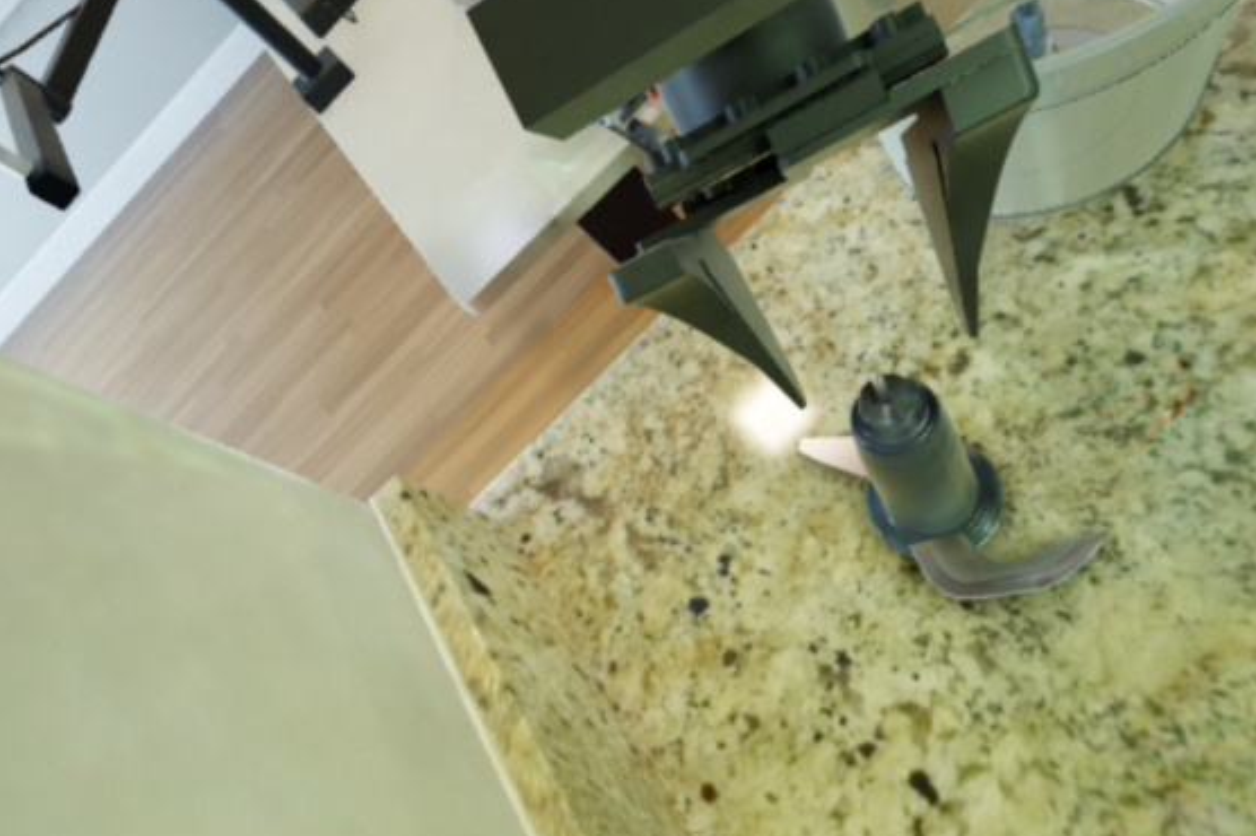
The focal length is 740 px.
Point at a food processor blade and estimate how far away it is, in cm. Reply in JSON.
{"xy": [913, 464], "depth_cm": 29.3}
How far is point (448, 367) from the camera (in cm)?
198.9
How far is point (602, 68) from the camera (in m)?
0.14
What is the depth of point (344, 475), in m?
2.02
